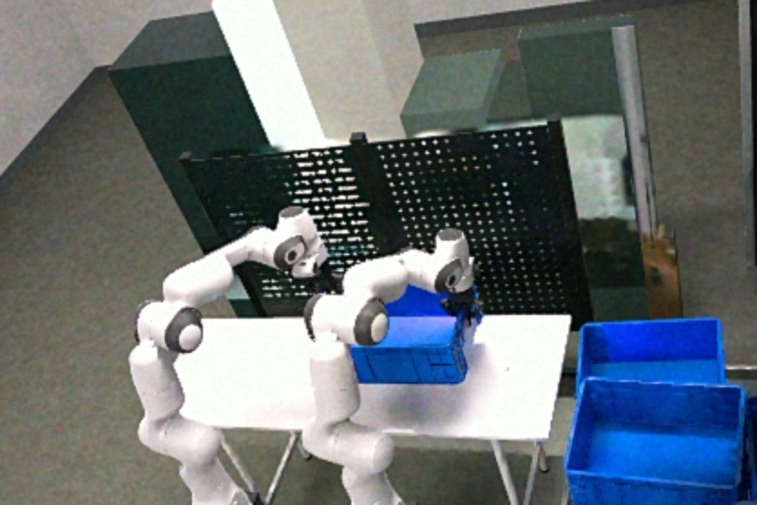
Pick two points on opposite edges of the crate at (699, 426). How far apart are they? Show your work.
True size ≈ 42.3 cm
Edge pixels: (567, 445), (744, 456)
Size in pixels = √((744 − 567)² + (456 − 445)²) = 177 px
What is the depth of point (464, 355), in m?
2.77
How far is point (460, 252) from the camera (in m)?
2.54
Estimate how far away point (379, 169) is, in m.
3.13
